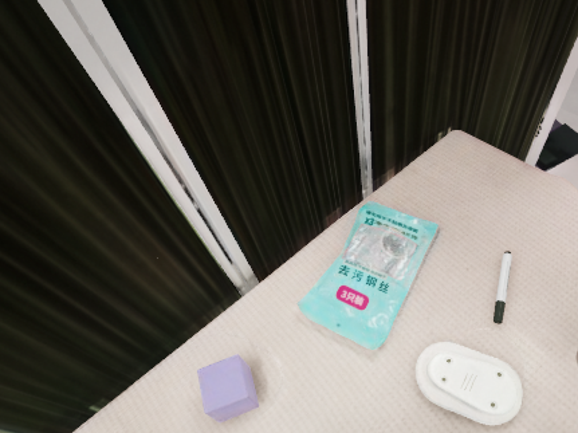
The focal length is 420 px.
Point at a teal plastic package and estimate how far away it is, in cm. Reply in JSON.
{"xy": [385, 243], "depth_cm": 78.4}
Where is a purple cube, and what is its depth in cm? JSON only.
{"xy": [229, 389], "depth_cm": 63.2}
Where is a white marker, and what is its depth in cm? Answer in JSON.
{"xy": [507, 266], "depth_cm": 74.3}
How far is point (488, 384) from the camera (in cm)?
62.5
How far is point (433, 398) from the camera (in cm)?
63.4
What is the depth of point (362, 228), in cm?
82.8
